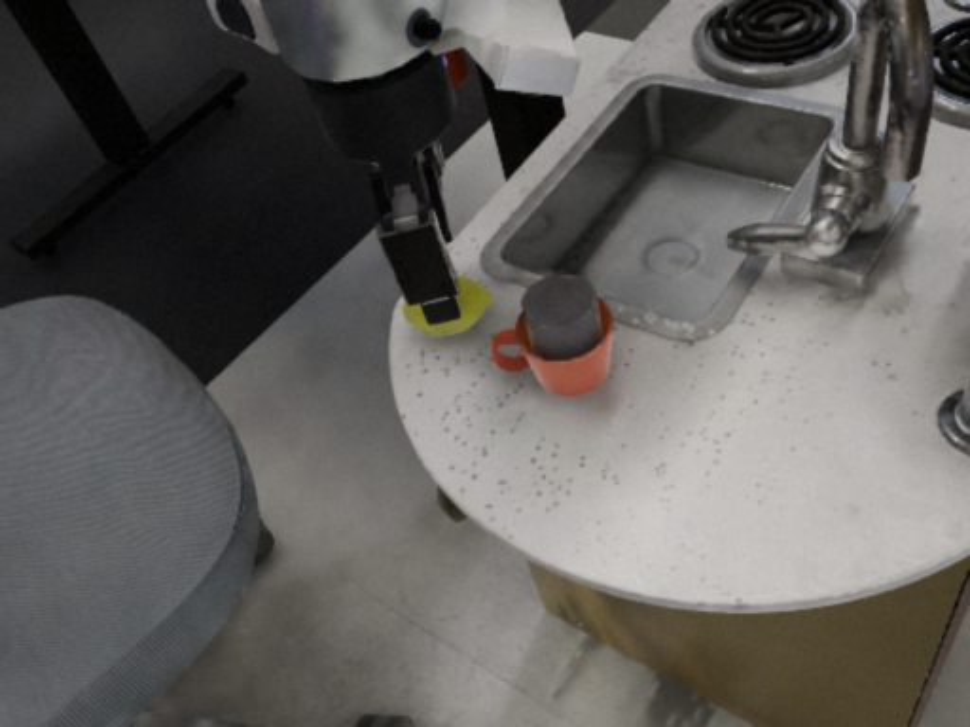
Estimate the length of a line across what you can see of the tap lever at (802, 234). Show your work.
Real size ≈ 6.7 cm
Edge pixels: (748, 254), (859, 215)
Size in the image = sqrt((859 - 748)^2 + (254 - 215)^2) = 118 px
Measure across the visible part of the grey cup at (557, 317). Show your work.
Real size ≈ 4.2 cm
Edge pixels: (524, 323), (598, 311)
Size in the image = sqrt((598 - 524)^2 + (323 - 311)^2) = 75 px
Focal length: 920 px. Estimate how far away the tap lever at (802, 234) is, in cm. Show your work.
Distance from the camera = focal length * real size / size in the image = 920 * 6.7 / 118 = 52.2 cm
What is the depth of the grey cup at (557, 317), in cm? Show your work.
Distance from the camera = focal length * real size / size in the image = 920 * 4.2 / 75 = 51.5 cm
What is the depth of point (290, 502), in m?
1.254
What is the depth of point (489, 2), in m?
0.450
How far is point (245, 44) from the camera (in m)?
2.132
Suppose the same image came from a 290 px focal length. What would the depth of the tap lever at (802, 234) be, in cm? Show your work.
Distance from the camera = focal length * real size / size in the image = 290 * 6.7 / 118 = 16.5 cm
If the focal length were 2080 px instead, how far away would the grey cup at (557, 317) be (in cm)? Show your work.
Distance from the camera = focal length * real size / size in the image = 2080 * 4.2 / 75 = 116.5 cm
